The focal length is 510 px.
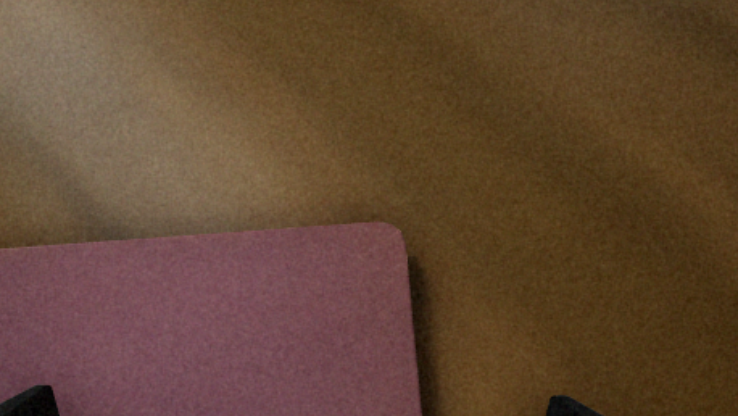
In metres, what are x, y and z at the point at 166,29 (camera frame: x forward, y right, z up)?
(0.157, -0.066, 0.057)

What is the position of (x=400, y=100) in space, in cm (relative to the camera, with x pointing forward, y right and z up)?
(15.2, 0.7, 3.1)

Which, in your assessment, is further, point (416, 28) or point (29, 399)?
point (416, 28)

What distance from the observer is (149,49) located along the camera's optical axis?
0.508 ft

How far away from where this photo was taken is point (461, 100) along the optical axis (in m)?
0.153

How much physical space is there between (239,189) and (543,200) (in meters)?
0.082

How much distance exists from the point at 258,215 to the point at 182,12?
0.074 m

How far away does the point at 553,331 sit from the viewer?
0.134 m

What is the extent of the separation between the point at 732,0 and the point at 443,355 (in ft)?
0.417

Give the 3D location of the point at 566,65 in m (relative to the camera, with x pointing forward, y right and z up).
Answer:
(0.157, 0.053, 0.039)

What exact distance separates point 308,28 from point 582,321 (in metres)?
0.112

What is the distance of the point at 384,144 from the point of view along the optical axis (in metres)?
0.148

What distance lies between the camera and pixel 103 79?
0.151 m

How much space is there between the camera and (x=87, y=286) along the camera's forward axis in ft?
0.390

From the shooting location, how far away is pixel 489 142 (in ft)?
0.489

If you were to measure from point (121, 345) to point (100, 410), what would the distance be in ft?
0.052

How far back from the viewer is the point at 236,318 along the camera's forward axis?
119 millimetres

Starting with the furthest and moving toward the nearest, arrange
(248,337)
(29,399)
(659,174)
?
(659,174), (248,337), (29,399)

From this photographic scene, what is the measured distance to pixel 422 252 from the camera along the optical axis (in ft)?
0.455

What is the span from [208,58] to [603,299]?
0.129 metres

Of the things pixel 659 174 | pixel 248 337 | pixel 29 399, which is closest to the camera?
pixel 29 399

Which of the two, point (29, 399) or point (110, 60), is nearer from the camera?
point (29, 399)
